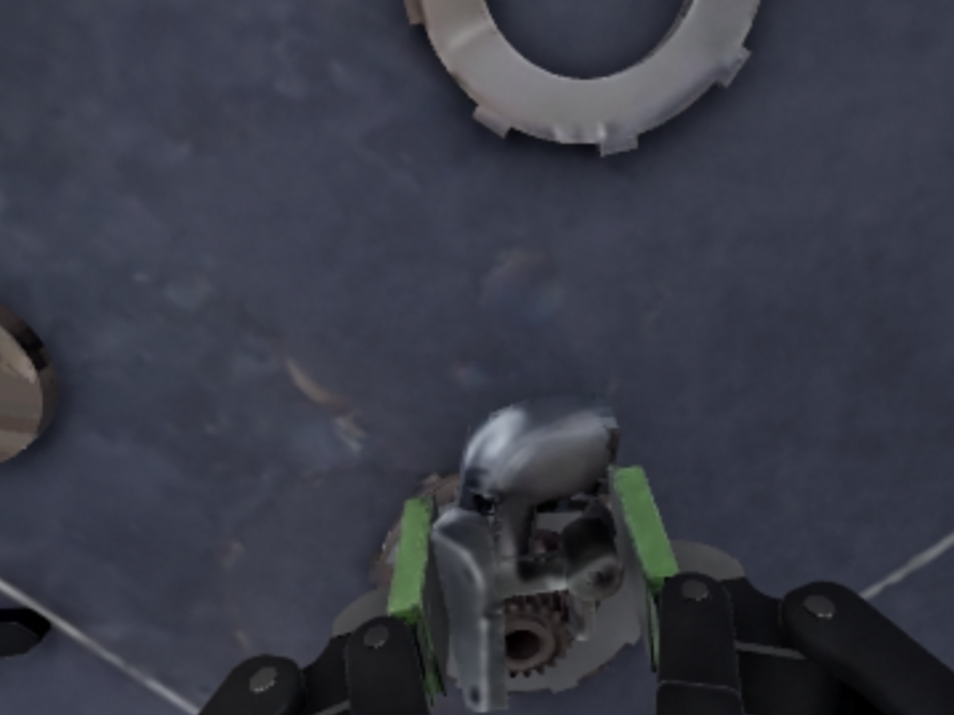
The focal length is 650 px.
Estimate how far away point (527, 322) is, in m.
0.224
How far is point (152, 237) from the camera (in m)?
0.212
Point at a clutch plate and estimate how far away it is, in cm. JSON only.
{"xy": [615, 118], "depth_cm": 19.1}
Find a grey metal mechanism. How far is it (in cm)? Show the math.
Pixel: (498, 570)
Edges: (436, 555), (616, 552)
Apparent size = √((616 − 436)² + (555 − 552)²) = 180 px
Physical size ≈ 3.9 cm
Depth = focal length × physical size ÷ apparent size = 650 × 3.9 ÷ 180 = 14.1 cm
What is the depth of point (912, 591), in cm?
26.7
